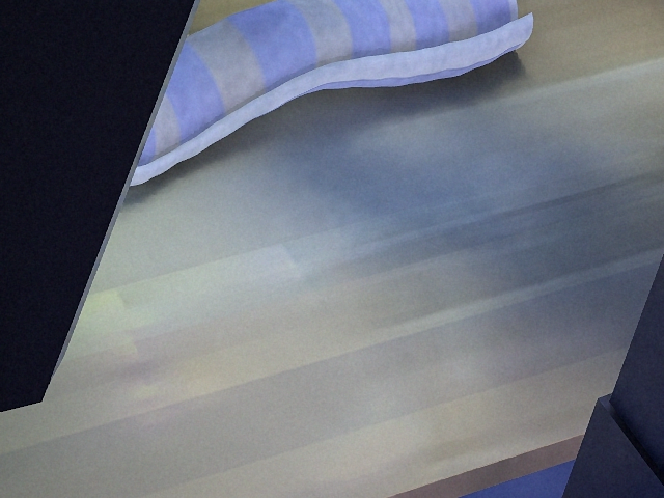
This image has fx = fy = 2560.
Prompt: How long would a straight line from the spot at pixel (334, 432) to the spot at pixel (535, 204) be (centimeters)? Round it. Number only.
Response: 17

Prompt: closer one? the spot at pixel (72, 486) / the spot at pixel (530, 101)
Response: spot at pixel (72, 486)

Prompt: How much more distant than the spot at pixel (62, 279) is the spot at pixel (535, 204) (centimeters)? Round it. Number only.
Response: 42

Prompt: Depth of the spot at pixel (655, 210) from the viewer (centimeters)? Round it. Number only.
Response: 115

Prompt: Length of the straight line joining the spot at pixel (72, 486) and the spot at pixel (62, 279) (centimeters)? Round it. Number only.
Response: 29

